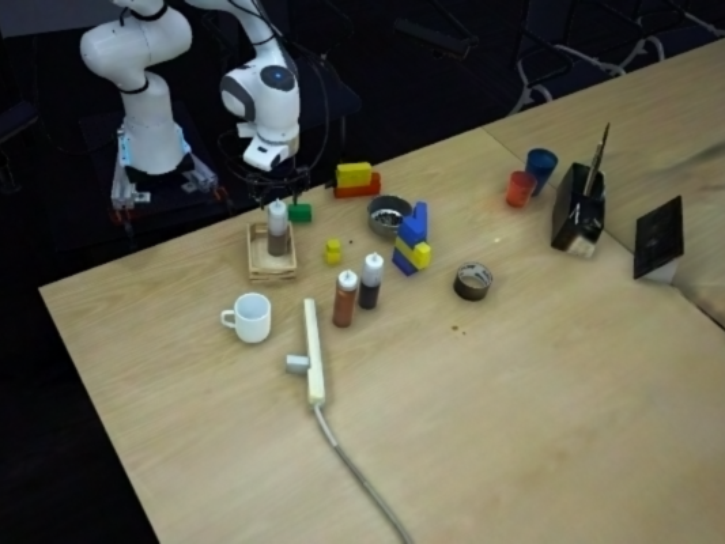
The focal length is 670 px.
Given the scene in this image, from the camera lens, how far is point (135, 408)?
136.7cm

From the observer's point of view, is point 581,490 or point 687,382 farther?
point 687,382

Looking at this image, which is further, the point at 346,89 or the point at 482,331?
the point at 346,89

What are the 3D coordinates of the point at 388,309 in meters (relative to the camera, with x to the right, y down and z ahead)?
(0.062, 0.090, 1.611)

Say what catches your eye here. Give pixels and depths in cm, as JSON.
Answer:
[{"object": "power strip", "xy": [312, 329], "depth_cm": 148.4}, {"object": "white mug", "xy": [245, 310], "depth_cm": 151.6}, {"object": "chair", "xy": [542, 29], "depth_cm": 300.5}, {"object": "black rectangular panel", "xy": [652, 244], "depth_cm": 178.1}, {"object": "wooden crate", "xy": [270, 267], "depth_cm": 165.5}, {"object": "sauce bottle", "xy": [278, 233], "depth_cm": 161.3}]

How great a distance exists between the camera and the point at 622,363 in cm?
157.4

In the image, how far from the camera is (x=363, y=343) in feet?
5.042

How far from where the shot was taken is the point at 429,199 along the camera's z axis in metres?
1.890

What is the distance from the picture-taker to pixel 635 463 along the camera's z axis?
1.404 metres

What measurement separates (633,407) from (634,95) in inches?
51.81

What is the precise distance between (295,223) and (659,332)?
3.128 feet

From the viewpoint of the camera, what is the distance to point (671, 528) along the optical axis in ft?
4.320

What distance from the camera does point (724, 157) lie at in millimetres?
2174

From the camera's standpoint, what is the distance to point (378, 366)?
4.918 ft

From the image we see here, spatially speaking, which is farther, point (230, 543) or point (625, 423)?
point (625, 423)

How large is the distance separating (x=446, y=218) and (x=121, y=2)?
3.129ft

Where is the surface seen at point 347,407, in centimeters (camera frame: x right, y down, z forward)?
(-3.2, 28.7, 142.2)

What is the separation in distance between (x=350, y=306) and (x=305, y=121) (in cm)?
127.6
